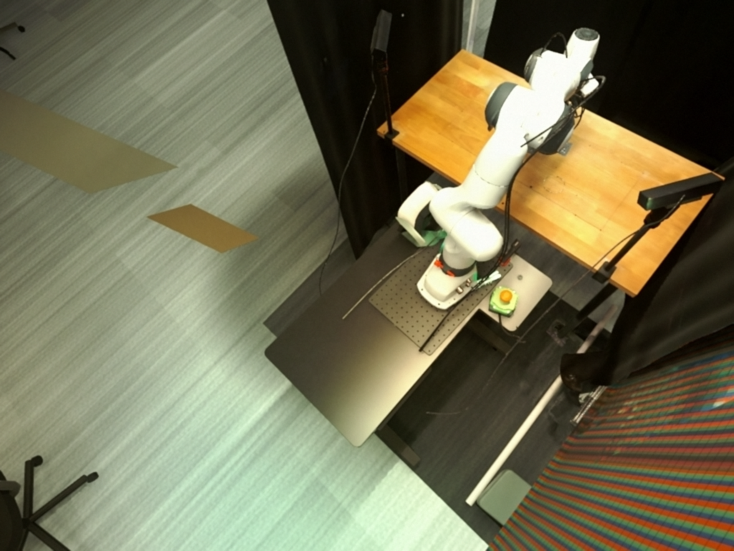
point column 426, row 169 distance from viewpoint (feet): 9
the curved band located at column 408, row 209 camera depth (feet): 5
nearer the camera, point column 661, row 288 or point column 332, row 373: point column 332, row 373
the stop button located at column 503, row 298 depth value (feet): 5
